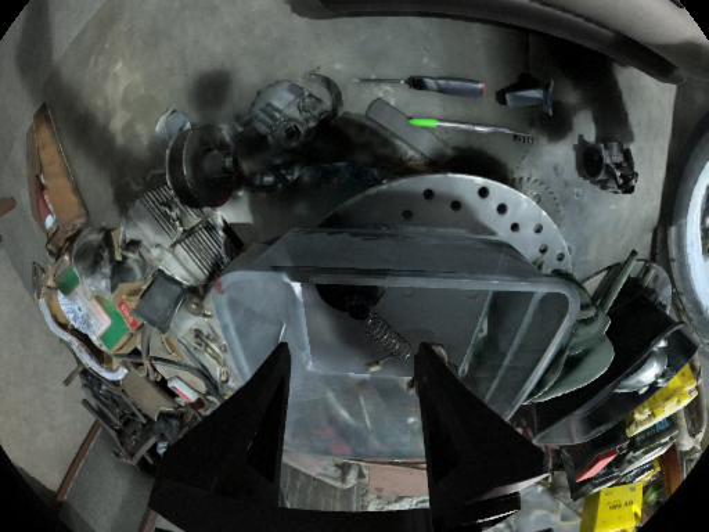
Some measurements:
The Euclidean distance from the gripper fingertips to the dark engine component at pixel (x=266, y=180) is 0.291m.
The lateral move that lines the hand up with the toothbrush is 0.094m to the right.
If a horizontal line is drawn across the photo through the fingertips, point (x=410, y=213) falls above it.
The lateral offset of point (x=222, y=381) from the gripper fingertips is 0.172m to the left.
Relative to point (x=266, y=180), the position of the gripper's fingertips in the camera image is lower.
